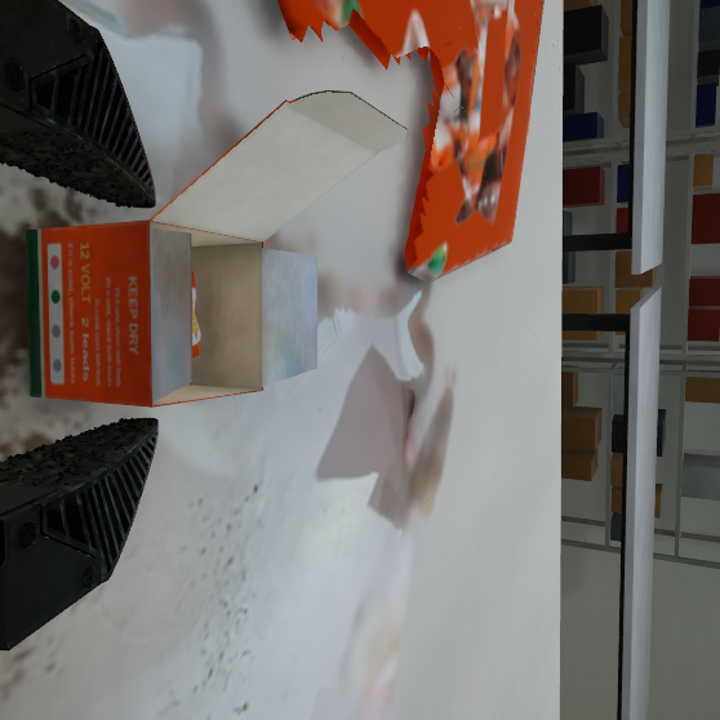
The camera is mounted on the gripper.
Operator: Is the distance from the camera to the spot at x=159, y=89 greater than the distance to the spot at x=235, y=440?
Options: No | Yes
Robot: No
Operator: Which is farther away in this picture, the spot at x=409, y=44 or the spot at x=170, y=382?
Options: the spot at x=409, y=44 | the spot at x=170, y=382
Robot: the spot at x=409, y=44
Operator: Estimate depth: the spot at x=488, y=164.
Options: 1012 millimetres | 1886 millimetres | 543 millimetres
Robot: 543 millimetres
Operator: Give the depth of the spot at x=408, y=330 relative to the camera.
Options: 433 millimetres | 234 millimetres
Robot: 433 millimetres
